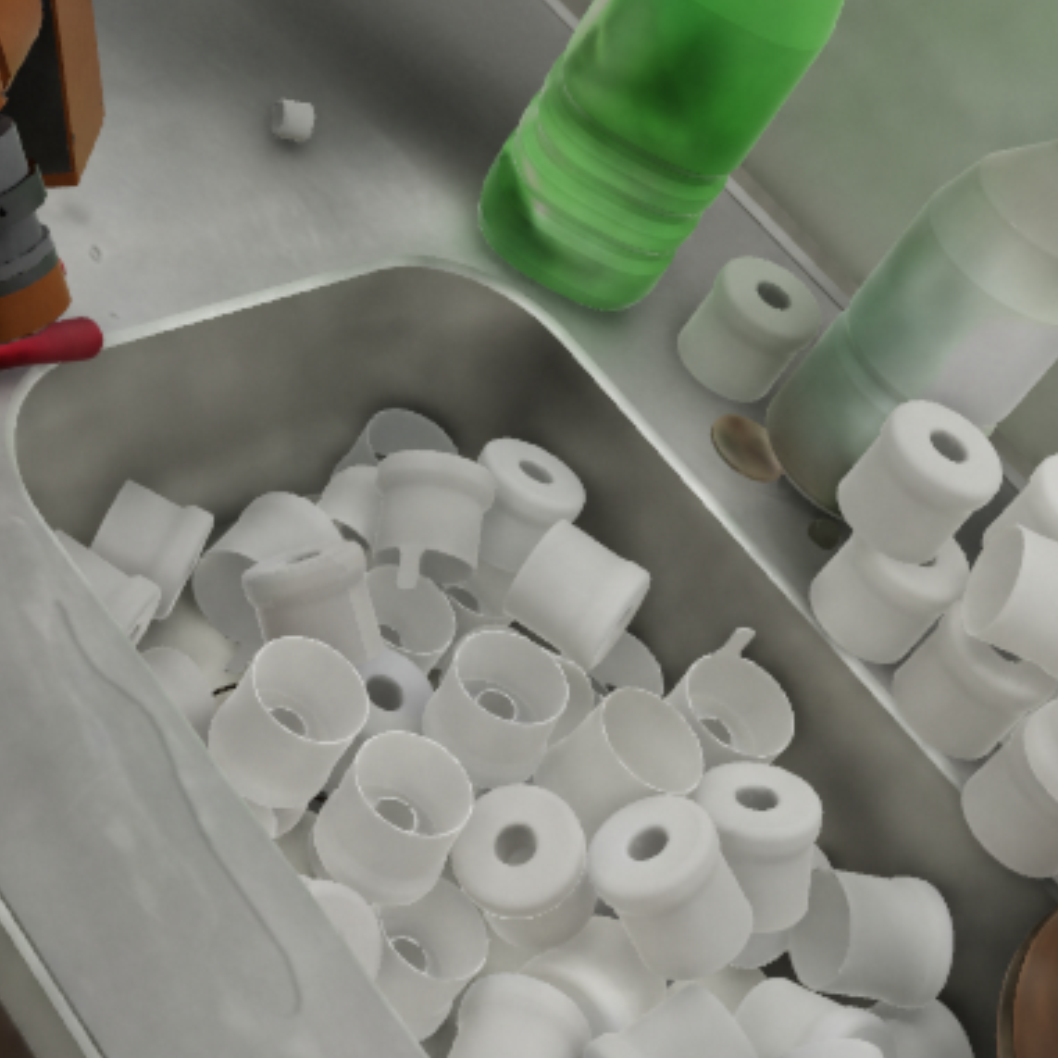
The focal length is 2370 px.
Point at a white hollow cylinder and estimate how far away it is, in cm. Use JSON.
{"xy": [501, 681], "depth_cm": 110.5}
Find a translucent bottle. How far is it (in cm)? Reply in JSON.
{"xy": [1053, 259], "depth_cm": 106.9}
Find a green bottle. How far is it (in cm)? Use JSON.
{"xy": [670, 126], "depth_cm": 114.6}
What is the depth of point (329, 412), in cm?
125.9
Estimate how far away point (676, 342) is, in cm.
123.7
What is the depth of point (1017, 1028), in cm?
96.8
